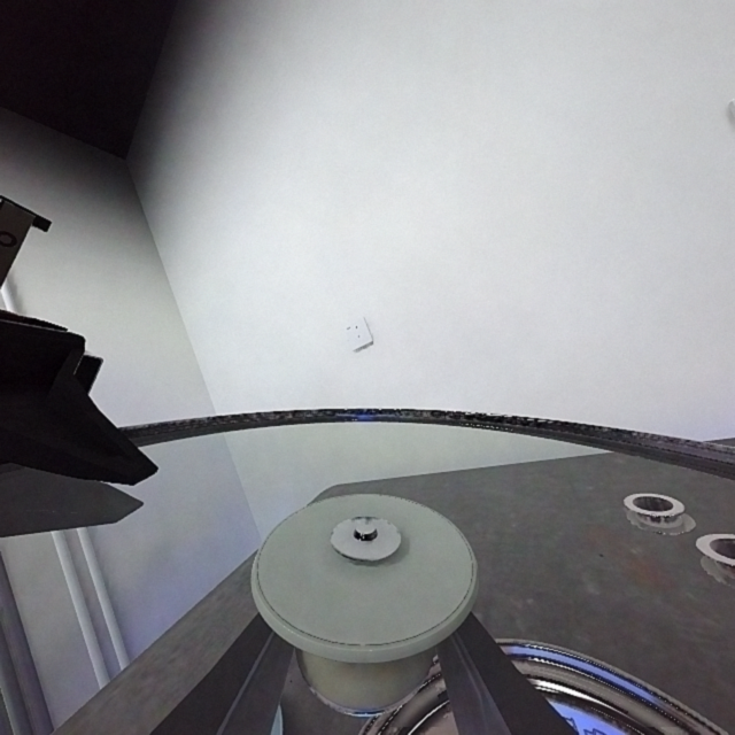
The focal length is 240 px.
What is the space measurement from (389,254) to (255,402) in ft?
2.962

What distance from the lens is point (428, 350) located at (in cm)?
69.3

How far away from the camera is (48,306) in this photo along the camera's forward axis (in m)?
0.993

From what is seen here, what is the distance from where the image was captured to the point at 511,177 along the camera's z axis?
539mm

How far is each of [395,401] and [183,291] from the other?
135.8 centimetres

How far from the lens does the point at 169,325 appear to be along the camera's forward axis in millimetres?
1320

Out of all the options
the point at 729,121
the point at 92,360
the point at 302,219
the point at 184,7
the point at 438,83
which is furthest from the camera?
the point at 184,7

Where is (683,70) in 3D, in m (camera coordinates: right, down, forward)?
(0.532, -0.499, 0.403)

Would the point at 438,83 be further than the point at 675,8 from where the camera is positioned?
Yes

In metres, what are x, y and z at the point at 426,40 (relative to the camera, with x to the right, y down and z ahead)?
(0.143, -0.790, 0.580)

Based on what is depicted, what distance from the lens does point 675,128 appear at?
0.416 metres

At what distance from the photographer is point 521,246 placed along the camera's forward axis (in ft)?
1.799

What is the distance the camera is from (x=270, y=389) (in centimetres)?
108.1

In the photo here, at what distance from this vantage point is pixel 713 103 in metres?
0.394

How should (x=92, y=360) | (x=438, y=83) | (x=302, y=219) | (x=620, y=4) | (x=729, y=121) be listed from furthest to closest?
(x=302, y=219) > (x=438, y=83) > (x=620, y=4) > (x=729, y=121) > (x=92, y=360)

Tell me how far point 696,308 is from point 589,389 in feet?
0.694

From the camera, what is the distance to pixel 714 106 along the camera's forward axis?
0.394 m

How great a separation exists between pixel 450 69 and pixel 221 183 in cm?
95.8

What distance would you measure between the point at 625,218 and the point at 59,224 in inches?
80.90

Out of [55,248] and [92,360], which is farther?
[55,248]

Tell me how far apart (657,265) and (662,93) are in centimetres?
29.0

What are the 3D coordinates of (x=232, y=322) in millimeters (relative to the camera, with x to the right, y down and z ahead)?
(-645, -217, 1147)

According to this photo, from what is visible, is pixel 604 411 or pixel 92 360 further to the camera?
pixel 604 411
